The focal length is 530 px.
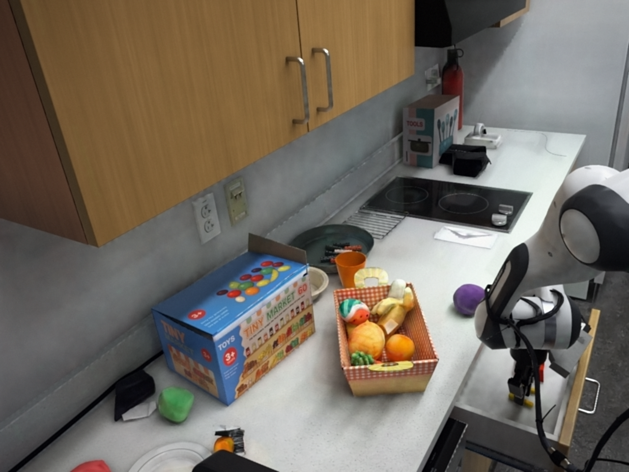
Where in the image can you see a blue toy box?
[216,319]

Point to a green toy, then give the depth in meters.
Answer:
(171, 402), 1.002 meters

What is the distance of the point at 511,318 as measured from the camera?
3.057ft

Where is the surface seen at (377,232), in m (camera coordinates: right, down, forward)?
(0.196, -0.011, 1.636)

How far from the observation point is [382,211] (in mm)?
1756

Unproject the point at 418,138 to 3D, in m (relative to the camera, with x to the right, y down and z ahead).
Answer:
(0.401, -0.377, 2.032)

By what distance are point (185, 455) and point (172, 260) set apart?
0.44m

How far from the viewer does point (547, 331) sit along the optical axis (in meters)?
0.94

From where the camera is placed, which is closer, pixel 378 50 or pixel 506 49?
pixel 378 50

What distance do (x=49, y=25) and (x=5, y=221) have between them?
0.47 meters

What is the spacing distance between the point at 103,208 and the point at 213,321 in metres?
0.45

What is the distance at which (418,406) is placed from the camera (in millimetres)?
1001

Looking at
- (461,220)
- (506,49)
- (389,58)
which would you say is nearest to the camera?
(389,58)

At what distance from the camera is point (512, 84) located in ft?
7.73

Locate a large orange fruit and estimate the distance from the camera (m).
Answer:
(362, 338), 1.055 m

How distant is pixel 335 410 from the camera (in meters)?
1.01

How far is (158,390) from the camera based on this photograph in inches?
43.29

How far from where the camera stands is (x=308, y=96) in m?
0.91

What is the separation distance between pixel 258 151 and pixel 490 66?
1895mm

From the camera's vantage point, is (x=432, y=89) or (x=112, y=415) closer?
(x=112, y=415)
